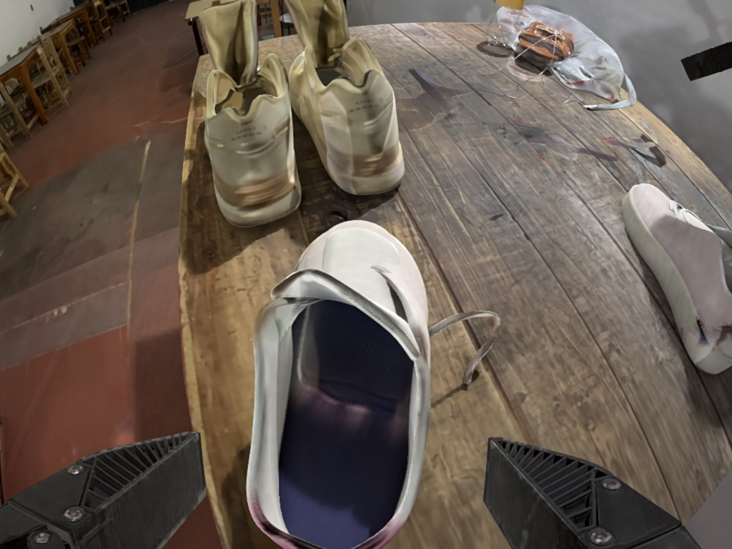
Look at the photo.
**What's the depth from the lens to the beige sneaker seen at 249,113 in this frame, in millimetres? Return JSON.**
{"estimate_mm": 269}

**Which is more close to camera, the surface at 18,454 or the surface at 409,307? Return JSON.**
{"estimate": "surface at 409,307"}

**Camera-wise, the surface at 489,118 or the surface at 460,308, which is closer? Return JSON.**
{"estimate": "surface at 460,308"}

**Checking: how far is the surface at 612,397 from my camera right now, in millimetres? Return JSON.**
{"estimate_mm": 253}

